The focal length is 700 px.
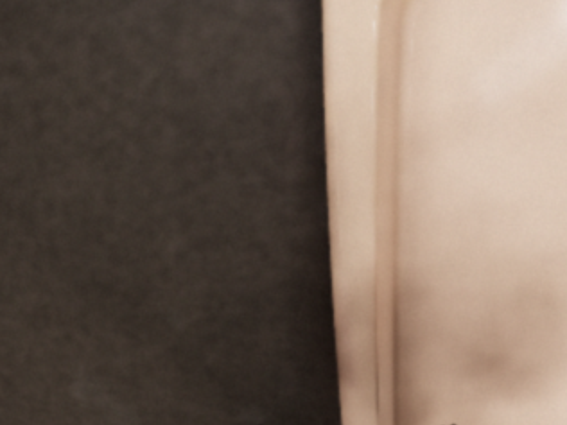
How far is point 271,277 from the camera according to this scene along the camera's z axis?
0.122 m

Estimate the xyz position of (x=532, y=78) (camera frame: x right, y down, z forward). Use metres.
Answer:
(0.035, -0.020, 0.094)

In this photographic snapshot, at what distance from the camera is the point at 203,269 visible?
0.123 meters

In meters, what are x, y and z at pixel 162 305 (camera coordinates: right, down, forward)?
(-0.023, 0.017, 0.129)

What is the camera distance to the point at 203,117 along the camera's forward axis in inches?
4.23

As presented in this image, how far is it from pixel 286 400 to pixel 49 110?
0.240 ft

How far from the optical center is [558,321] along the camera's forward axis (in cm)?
11.7

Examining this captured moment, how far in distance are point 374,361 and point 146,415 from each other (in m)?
0.060

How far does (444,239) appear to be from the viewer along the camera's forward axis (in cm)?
11.1

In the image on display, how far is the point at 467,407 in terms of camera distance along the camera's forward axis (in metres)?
0.131

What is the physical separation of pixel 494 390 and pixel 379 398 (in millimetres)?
25

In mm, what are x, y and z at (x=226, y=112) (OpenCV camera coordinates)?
(-9, -15, 106)

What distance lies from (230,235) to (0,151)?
0.043m

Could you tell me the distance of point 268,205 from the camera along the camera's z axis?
115 millimetres

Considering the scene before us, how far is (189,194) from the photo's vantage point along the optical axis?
0.115 meters

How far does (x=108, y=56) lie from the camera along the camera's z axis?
0.104 meters
